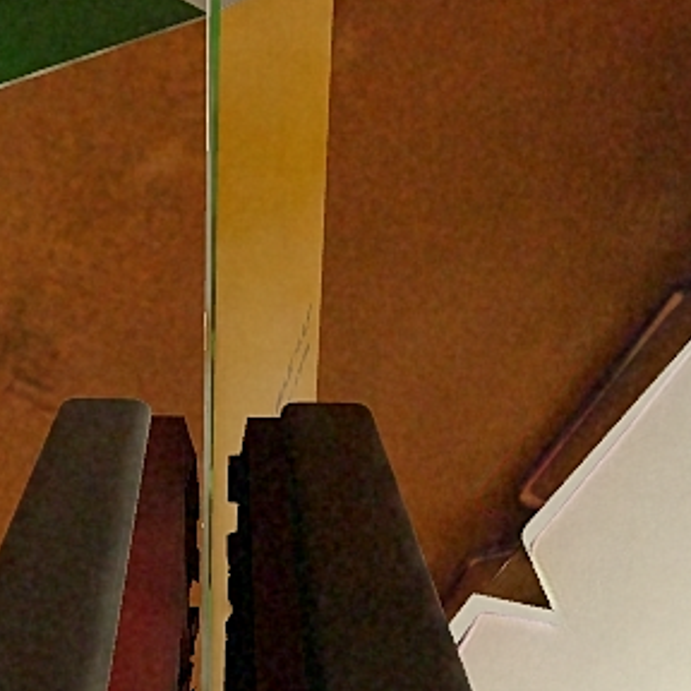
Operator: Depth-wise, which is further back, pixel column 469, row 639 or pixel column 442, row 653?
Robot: pixel column 469, row 639
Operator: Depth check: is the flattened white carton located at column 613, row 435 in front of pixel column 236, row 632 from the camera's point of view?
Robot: nope
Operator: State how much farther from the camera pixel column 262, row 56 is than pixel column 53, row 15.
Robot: about 3.7 cm
